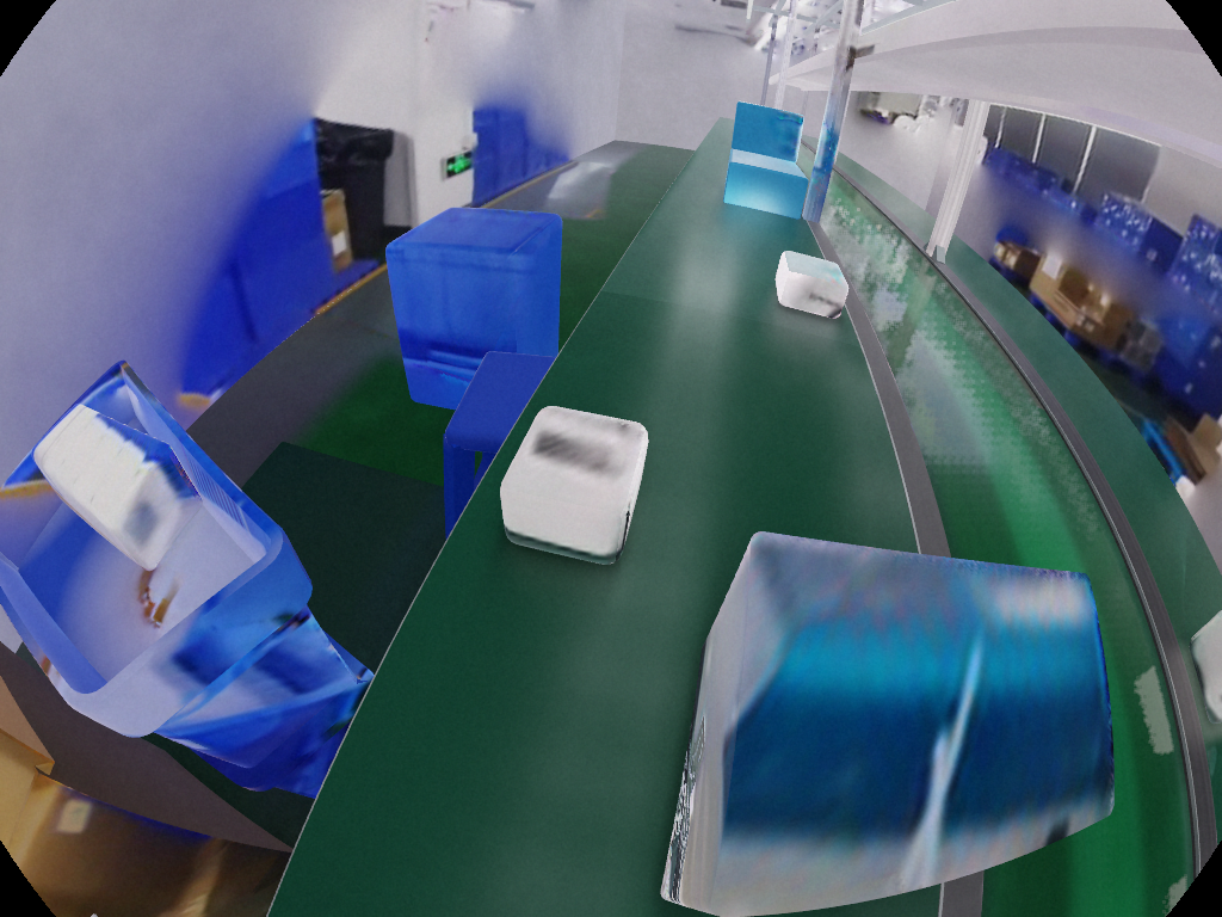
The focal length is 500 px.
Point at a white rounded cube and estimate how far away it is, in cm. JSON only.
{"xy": [545, 508], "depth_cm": 29.7}
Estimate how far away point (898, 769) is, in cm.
13.6
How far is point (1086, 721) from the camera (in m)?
0.137
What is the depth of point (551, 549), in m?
0.325
